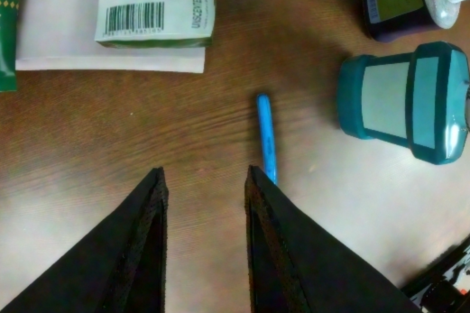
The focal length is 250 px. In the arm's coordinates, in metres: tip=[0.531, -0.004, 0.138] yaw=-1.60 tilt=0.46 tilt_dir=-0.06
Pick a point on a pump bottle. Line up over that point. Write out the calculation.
Pump bottle: at (416, 9)
Where the gripper would land: (203, 128)
Gap right in the image ≈ 0.171 m
Gap up in the image ≈ 0.105 m
Image right, in the arm's axes = (cos(yaw), sin(yaw)) = (cos(-1.60), sin(-1.60)) = (-0.029, -1.000)
Image up, in the arm's axes = (-sin(yaw), cos(yaw)) = (1.000, -0.029)
Move = gap right * image right + gap up * image up = 0.171 * (-0.029, -1.000) + 0.105 * (1.000, -0.029) = (0.100, -0.174) m
Goal = tip + move = (0.531, -0.004) + (0.100, -0.174) = (0.631, -0.178) m
Length of the move = sqrt(0.100^2 + (-0.174)^2) = 0.201 m
Lined up before moving (within 0.02 m)? 0.201 >= 0.02, so no
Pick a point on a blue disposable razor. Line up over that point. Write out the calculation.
Blue disposable razor: at (270, 143)
Where the gripper would land: (203, 128)
Gap right in the image ≈ 0.057 m
Gap up in the image ≈ -0.012 m
Image right, in the arm's axes = (cos(yaw), sin(yaw)) = (cos(-1.60), sin(-1.60)) = (-0.029, -1.000)
Image up, in the arm's axes = (-sin(yaw), cos(yaw)) = (1.000, -0.029)
Move = gap right * image right + gap up * image up = 0.057 * (-0.029, -1.000) + (-0.012) * (1.000, -0.029) = (-0.014, -0.057) m
Goal = tip + move = (0.531, -0.004) + (-0.014, -0.057) = (0.517, -0.061) m
Length of the move = sqrt((-0.014)^2 + (-0.057)^2) = 0.059 m
Lined up before moving (within 0.02 m)? 0.059 >= 0.02, so no
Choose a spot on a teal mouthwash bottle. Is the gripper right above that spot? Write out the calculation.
Teal mouthwash bottle: at (379, 87)
Where the gripper would land: (203, 128)
Gap right in the image ≈ 0.134 m
Gap up in the image ≈ 0.038 m
Image right, in the arm's axes = (cos(yaw), sin(yaw)) = (cos(-1.60), sin(-1.60)) = (-0.029, -1.000)
Image up, in the arm's axes = (-sin(yaw), cos(yaw)) = (1.000, -0.029)
Move = gap right * image right + gap up * image up = 0.134 * (-0.029, -1.000) + 0.038 * (1.000, -0.029) = (0.034, -0.135) m
Goal = tip + move = (0.531, -0.004) + (0.034, -0.135) = (0.565, -0.139) m
Length of the move = sqrt(0.034^2 + (-0.135)^2) = 0.139 m
Lined up (within 0.02 m)? 0.139 >= 0.02, so no
